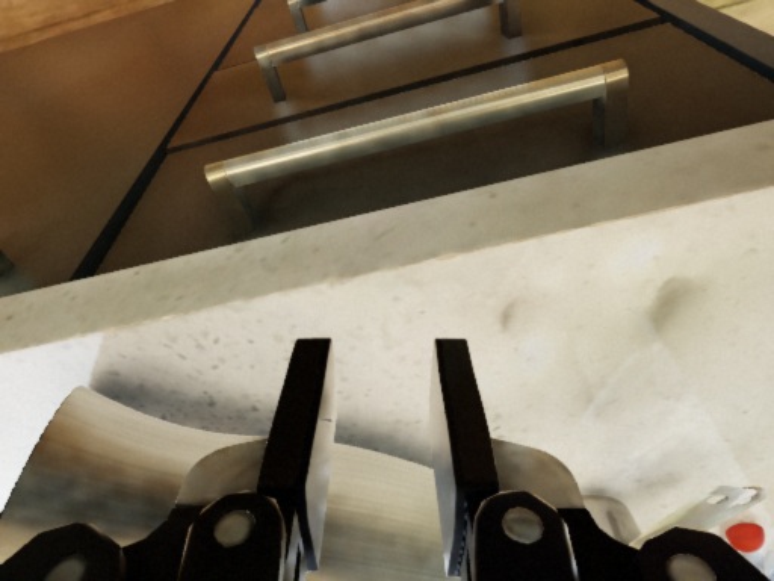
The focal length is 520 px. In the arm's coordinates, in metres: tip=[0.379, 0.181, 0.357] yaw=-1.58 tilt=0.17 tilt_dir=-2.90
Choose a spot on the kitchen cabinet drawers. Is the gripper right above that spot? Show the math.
Kitchen cabinet drawers: at (417, 35)
Spot straight below the gripper: (366, 24)
Gap right in the image ≈ 0.038 m
Gap up in the image ≈ -0.024 m
Image right, in the arm's axes = (cos(yaw), sin(yaw)) = (cos(-1.58), sin(-1.58)) = (-0.009, -1.000)
Image up, in the arm's axes = (-sin(yaw), cos(yaw)) = (1.000, -0.009)
Move = gap right * image right + gap up * image up = 0.038 * (-0.009, -1.000) + (-0.024) * (1.000, -0.009) = (-0.024, -0.038) m
Target = tip + move = (0.379, 0.181) + (-0.024, -0.038) = (0.355, 0.143) m
Distance to move = sqrt((-0.024)^2 + (-0.038)^2) = 0.045 m
Lined up (within 0.02 m)? 0.045 >= 0.02, so no
